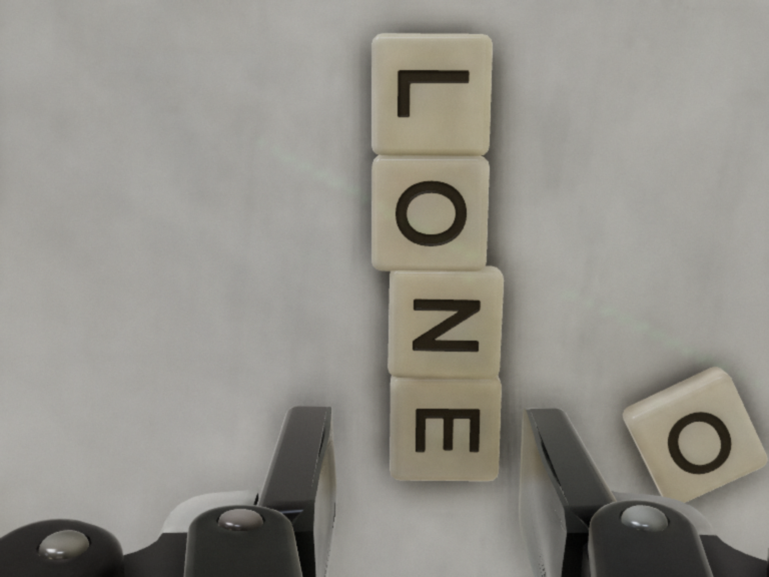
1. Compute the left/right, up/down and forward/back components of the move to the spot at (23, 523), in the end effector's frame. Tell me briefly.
Shift 74 millimetres left, 18 millimetres down and 14 millimetres forward.
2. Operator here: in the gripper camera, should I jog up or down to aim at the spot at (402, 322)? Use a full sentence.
In the wrist camera image, pointing straight at the spot at (402, 322) requires the gripper to move up.
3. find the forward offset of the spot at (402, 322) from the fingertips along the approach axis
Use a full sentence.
Along the tool axis, the spot at (402, 322) sits beyond the tool tip by 8 millimetres.
